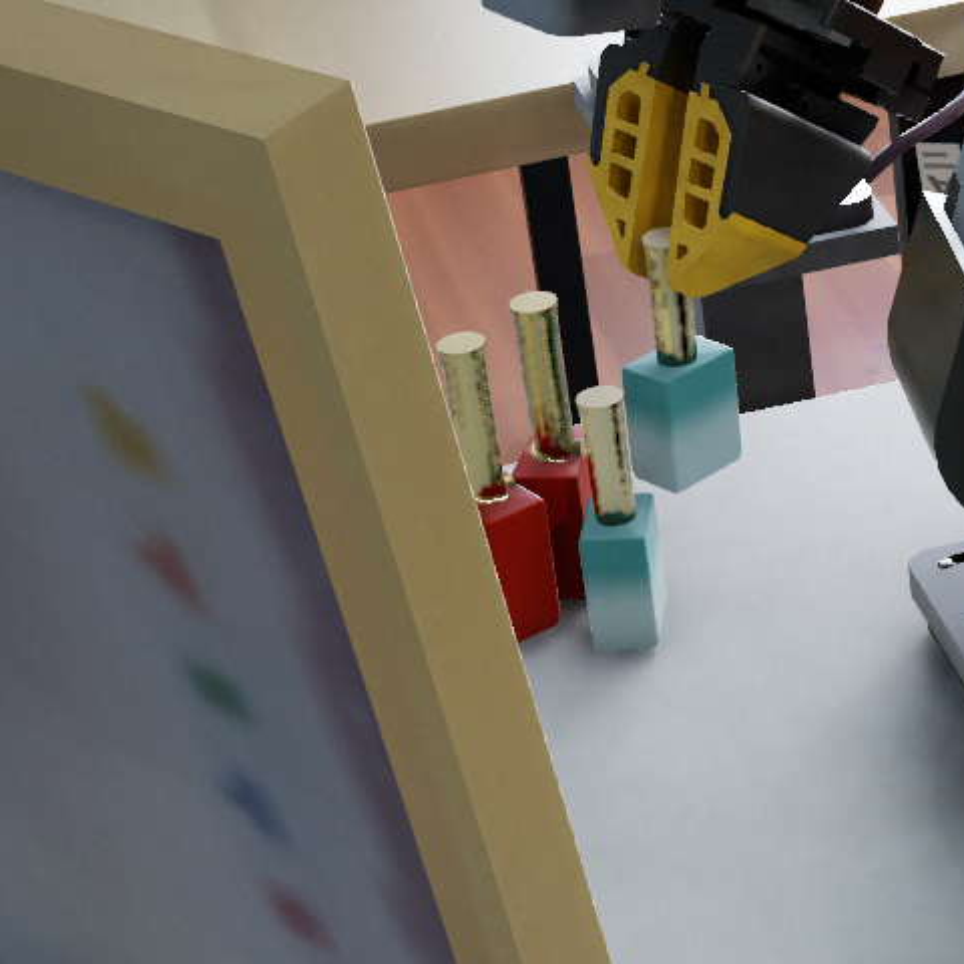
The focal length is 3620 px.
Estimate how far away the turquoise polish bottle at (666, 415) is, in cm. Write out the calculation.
Physical span ≈ 3.6 cm
Edge pixels: (626, 420), (738, 409)
Apparent span = sqrt((738 - 626)^2 + (420 - 409)^2) = 113 px
Depth = focal length * physical span / apparent span = 3620 * 3.6 / 113 = 115.3 cm
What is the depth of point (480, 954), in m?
0.602
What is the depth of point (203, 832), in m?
0.663
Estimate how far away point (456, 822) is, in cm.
58.2
